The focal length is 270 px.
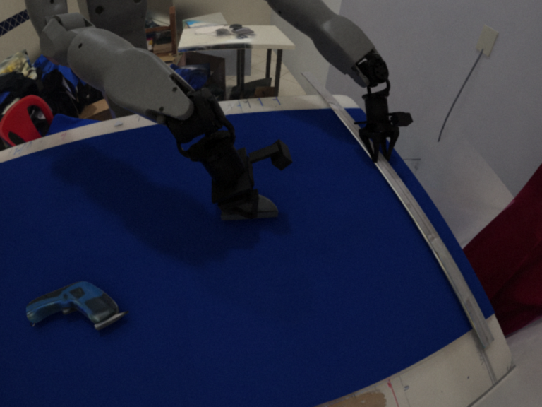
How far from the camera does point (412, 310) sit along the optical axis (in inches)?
16.12

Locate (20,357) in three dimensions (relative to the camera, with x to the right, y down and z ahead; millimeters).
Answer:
(-444, 274, 280)

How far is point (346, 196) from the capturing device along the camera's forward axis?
0.565m

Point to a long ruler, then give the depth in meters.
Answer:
[459,290], 0.416 meters

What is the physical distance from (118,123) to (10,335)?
2.028ft

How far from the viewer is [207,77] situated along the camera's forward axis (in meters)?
1.771

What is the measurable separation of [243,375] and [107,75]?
19.34 inches

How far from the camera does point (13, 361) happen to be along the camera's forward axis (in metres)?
0.271

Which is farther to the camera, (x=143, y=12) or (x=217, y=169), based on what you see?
(x=143, y=12)

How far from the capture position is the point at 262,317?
1.300 feet

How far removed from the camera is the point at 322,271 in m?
0.453

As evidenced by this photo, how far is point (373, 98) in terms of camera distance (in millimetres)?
571

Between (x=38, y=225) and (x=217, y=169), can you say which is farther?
(x=38, y=225)

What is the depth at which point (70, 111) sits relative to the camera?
5.223 ft

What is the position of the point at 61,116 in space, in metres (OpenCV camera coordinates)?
(-1.198, -0.495, 1.184)

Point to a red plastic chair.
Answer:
[19, 119]

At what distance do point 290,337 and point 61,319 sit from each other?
0.395m

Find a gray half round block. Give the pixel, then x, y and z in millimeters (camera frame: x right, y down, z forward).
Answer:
(267, 210), at (-6, 12, 500)

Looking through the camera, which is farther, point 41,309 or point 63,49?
point 63,49

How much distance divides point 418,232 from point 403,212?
0.056 metres
